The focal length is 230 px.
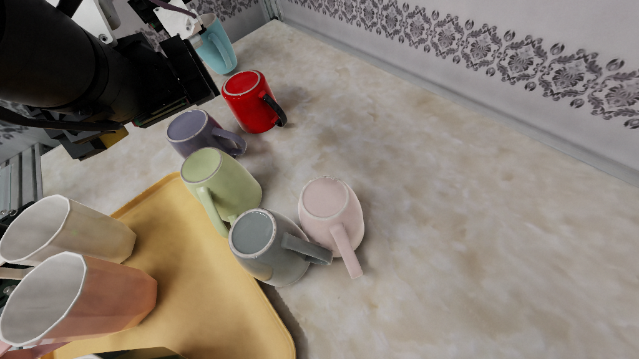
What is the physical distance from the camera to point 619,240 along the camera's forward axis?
0.855 ft

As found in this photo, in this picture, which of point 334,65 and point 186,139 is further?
point 334,65

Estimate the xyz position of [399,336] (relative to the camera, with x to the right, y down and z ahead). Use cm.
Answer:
(8.8, 17.3, 25.1)

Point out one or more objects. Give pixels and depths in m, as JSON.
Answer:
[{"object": "yellow green mug", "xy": [238, 190], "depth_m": 0.315}, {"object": "red mug", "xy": [249, 86], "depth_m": 0.397}, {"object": "light pink mug", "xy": [320, 216], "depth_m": 0.230}, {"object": "gray mug", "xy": [273, 254], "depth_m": 0.229}]

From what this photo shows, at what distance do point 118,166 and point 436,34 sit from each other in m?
0.669

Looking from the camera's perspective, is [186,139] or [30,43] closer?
[30,43]

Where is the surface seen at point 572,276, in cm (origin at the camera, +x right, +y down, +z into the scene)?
(27.9, 10.7, 25.2)

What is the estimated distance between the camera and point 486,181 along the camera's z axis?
1.058 feet

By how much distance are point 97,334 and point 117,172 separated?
333mm

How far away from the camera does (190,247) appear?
0.348 m

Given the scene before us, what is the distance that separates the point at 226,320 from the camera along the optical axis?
28.7 centimetres

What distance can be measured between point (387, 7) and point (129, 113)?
0.473m

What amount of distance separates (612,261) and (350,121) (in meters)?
0.375

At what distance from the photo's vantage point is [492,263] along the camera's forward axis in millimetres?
271

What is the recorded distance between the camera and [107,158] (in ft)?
1.622

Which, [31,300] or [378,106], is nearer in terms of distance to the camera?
[31,300]

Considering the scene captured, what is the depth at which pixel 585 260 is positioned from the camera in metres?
0.257

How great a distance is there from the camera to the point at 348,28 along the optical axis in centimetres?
54.9
